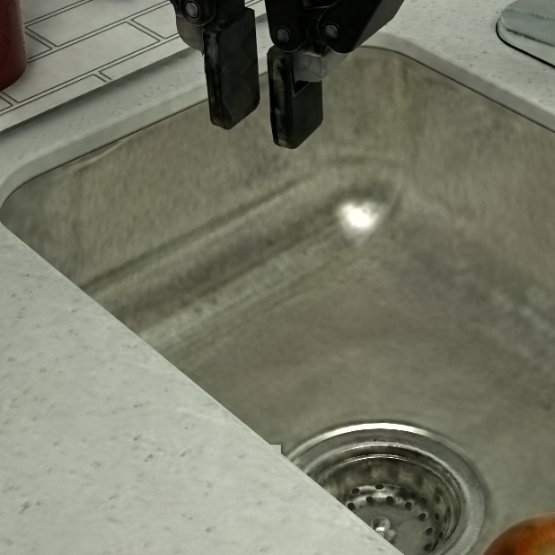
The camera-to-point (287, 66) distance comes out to 45.1 cm.
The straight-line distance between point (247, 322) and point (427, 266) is 12.0 cm.
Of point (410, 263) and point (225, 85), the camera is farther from point (410, 263).
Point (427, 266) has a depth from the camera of 88.6 cm.
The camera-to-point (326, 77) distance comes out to 85.7 cm.
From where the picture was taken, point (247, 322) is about 85.9 cm away.
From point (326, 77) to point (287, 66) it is 41.1 cm.
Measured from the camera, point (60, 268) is 79.3 cm away.
